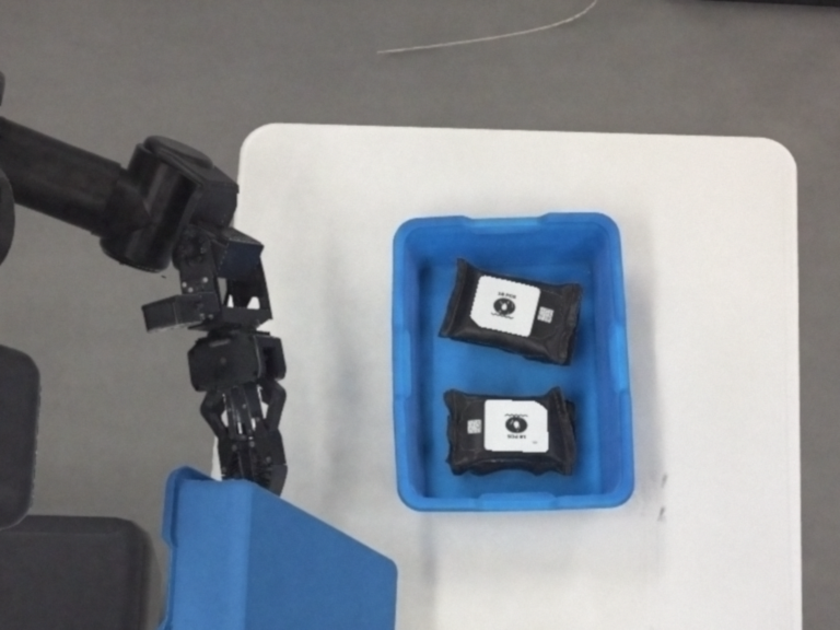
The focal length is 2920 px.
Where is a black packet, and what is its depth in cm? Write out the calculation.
Position in the image: (483, 435)
Edge pixels: (446, 429), (570, 426)
Size in pixels = sqrt((570 - 446)**2 + (429 - 426)**2) = 124 px
Physical size ~ 12.8 cm
Depth = focal length * physical size / size in pixels = 2920 * 12.8 / 124 = 301.4 cm
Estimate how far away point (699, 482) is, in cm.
301.9
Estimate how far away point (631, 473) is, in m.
2.940
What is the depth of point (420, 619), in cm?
297.0
